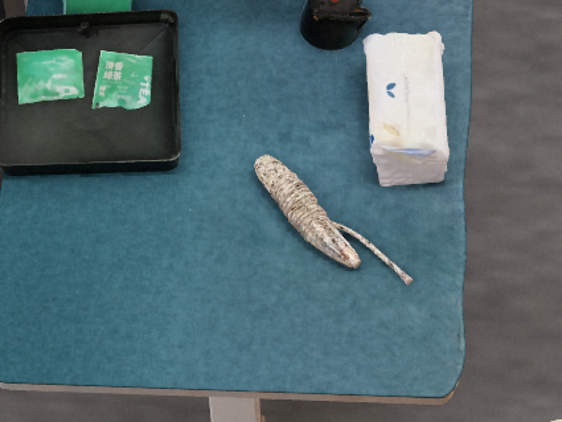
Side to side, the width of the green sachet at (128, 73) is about 0.08 metres.
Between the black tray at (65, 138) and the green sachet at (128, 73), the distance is 0.14 metres.
